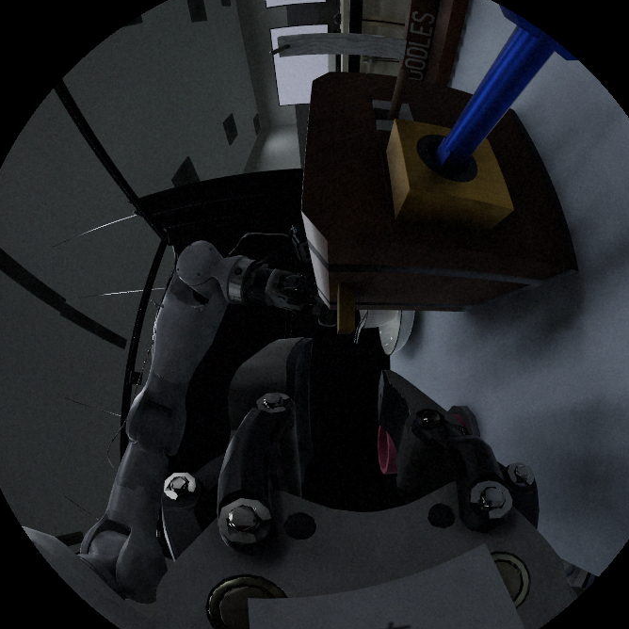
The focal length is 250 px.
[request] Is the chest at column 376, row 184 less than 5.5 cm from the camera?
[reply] No
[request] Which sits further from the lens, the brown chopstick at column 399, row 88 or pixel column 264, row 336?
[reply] My answer is pixel column 264, row 336.
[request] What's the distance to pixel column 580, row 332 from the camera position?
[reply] It's about 7.1 cm away.
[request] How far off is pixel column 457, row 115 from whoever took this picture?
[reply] Close to 8.7 cm.
